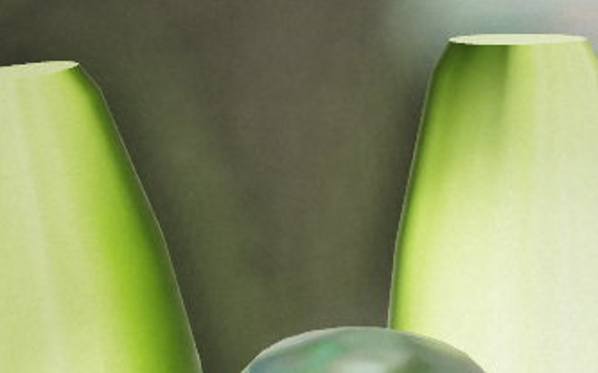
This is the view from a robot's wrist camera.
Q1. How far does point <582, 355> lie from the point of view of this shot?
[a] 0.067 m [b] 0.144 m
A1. [b]

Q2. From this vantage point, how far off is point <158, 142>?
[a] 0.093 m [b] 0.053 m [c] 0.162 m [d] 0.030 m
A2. [c]

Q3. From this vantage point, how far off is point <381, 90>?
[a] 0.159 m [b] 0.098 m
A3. [a]

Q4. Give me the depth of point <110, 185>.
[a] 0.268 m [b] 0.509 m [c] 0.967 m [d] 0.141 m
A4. [d]

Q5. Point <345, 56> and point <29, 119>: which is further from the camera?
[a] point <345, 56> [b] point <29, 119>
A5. [a]

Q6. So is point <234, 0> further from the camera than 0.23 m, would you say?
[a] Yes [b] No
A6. [b]

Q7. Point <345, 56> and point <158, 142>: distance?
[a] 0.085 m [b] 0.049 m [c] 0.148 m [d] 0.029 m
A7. [d]

